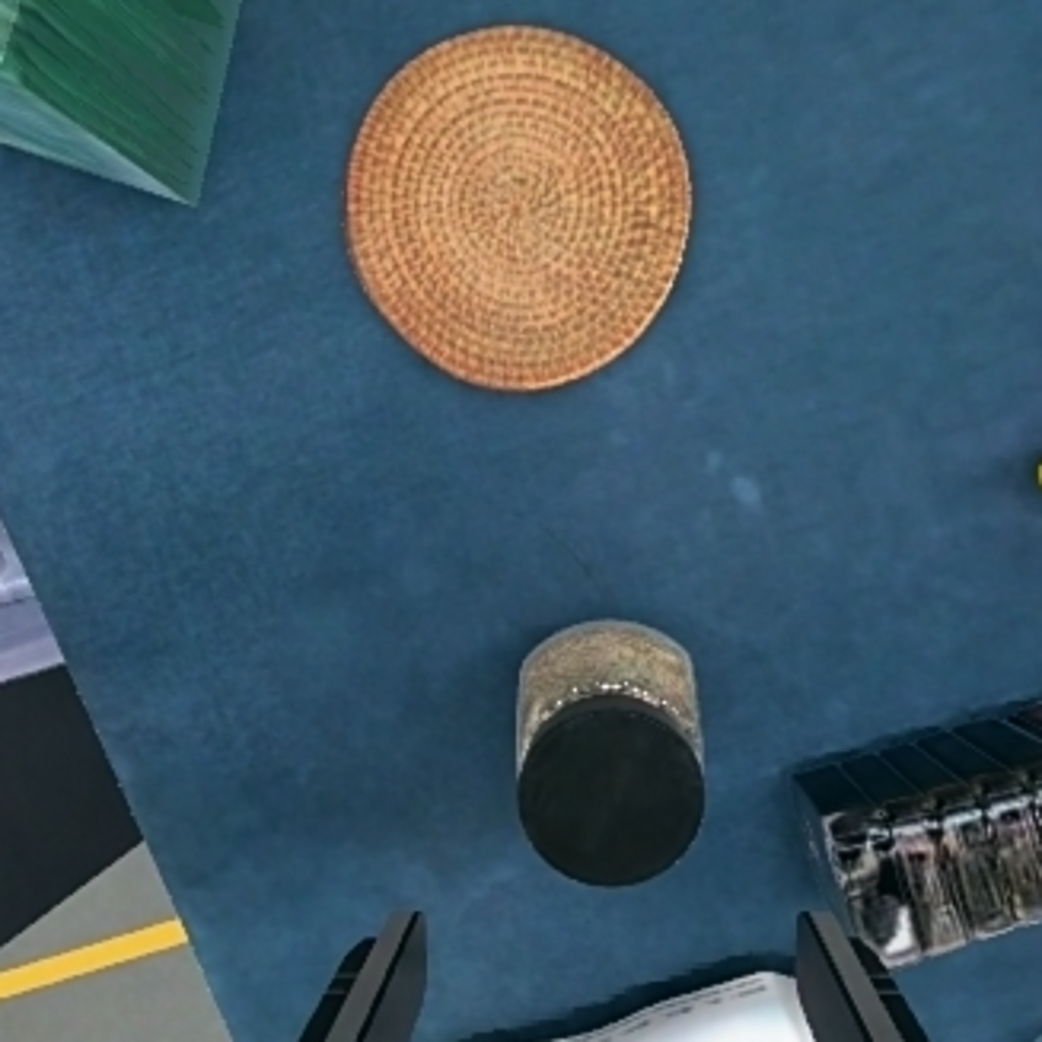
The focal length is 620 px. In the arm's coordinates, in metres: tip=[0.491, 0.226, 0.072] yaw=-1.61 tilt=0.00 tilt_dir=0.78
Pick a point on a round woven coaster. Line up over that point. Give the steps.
Round woven coaster: pixel (556, 231)
Spot straight below the gripper: (608, 800)
Gap right in the image ≈ -0.023 m
Gap up in the image ≈ 0.223 m
Image right, in the arm's axes = (cos(yaw), sin(yaw)) = (cos(-1.61), sin(-1.61)) = (-0.039, -0.999)
Image up, in the arm's axes = (-sin(yaw), cos(yaw)) = (0.999, -0.039)
Move = gap right × image right + gap up × image up = -0.023 × (-0.039, -0.999) + 0.223 × (0.999, -0.039) = (0.224, 0.014) m
New position = tip + move = (0.491, 0.226) + (0.224, 0.014) = (0.715, 0.240) m
Length of the move = √(0.224² + 0.014²) = 0.224 m
Lined up to begin with (within 0.02 m)? 0.224 ≥ 0.02, so no
